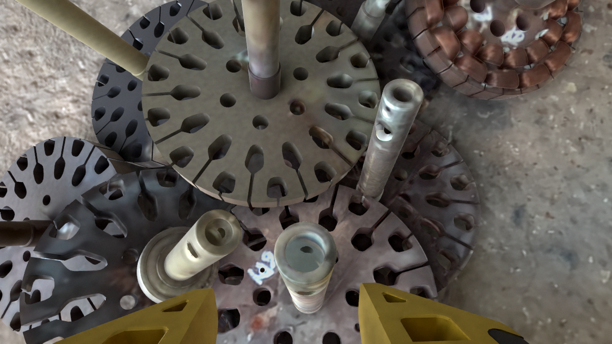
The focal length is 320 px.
To be level with the olive bare stator seen at [251, 85], the gripper must still advance 120 millimeters.
To point right at the olive bare stator seen at [251, 85], I need to shift 21 millimeters to the left and 37 millimeters up.
Between the spot at [421, 204] and the dark grey bare stator seen at [192, 257], my fingertips are closest to the dark grey bare stator seen at [192, 257].
To bring the jaws onto the spot at [57, 106] vertically in the wrist view, the gripper should travel 3 millimeters up.
The left/right gap between the gripper fingers and the spot at [333, 102] measures 27 millimeters to the right.
The lateral correction needed for the spot at [57, 106] is to the left.
